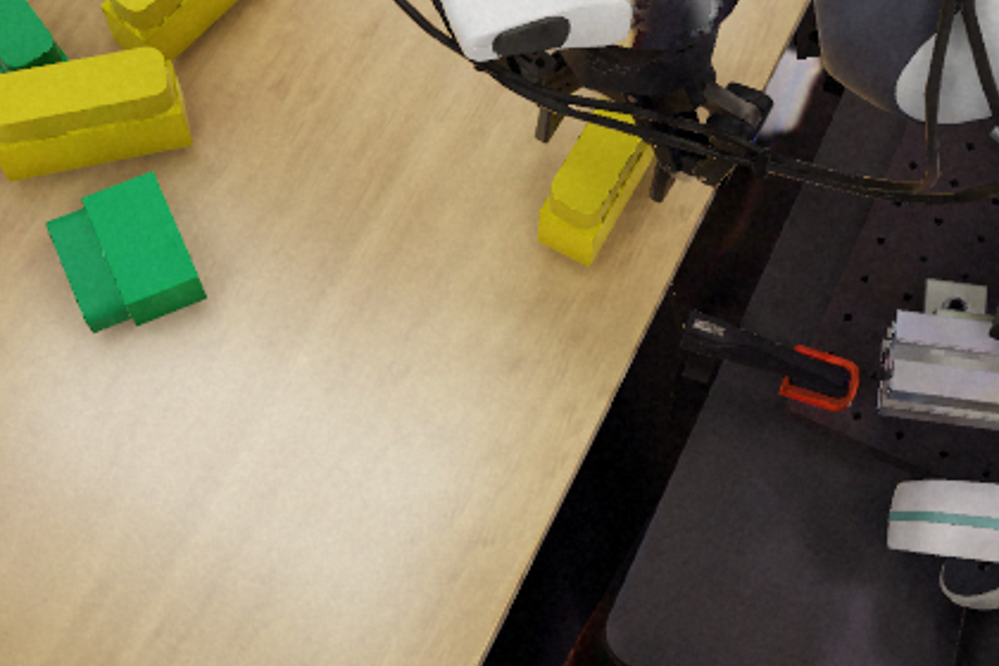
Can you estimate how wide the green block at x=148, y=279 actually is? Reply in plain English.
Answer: My estimate is 0.059 m.
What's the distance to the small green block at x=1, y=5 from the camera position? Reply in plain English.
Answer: 0.921 m, roughly.
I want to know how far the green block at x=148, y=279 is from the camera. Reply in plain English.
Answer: That's 0.886 m.
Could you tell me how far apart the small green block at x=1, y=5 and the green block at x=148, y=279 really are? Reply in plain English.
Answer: Straight line: 0.169 m.
